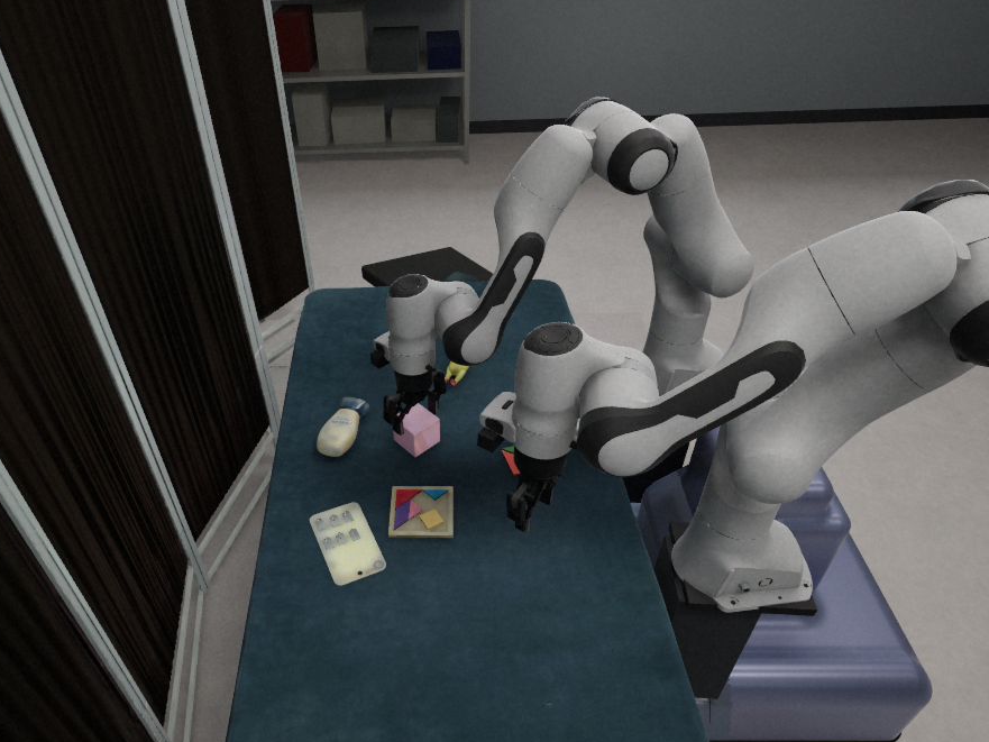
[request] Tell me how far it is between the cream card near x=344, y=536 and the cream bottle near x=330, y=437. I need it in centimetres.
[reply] As the crow flies, the cream card near x=344, y=536 to the cream bottle near x=330, y=437 is 23 centimetres.
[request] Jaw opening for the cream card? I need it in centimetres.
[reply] The estimated width of the cream card is 10 centimetres.
